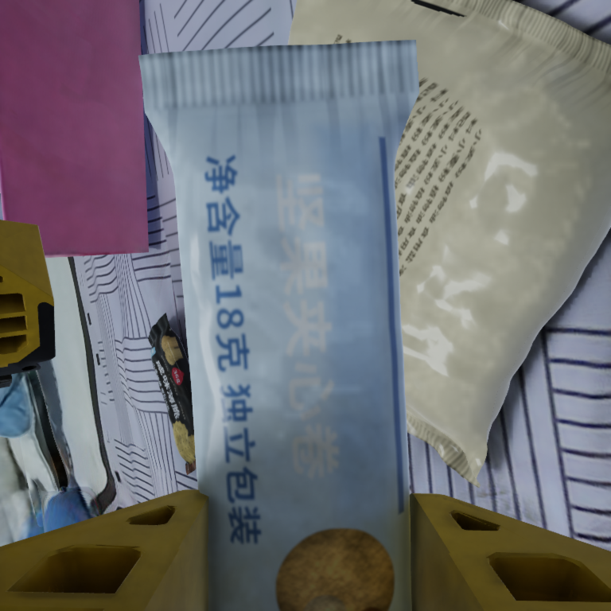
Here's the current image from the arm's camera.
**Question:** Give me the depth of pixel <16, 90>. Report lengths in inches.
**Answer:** approx. 15.7 in

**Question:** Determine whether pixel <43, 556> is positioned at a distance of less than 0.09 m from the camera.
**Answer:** yep

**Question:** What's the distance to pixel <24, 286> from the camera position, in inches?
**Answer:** approx. 8.1 in

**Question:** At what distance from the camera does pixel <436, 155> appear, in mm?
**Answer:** approx. 168 mm

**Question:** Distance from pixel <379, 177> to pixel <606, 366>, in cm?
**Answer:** approx. 12.7 cm

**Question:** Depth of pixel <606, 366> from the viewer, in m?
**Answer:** approx. 0.171 m

